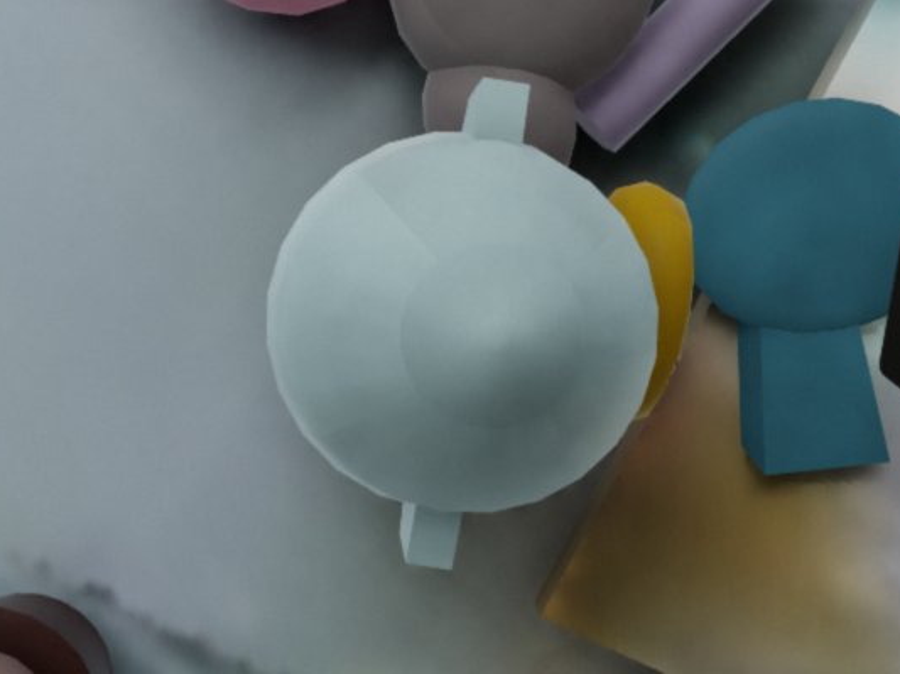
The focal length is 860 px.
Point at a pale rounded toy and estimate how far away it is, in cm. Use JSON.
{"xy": [455, 360], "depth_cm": 5.4}
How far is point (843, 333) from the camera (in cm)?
11.7
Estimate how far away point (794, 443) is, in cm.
11.8
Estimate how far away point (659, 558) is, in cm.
12.2
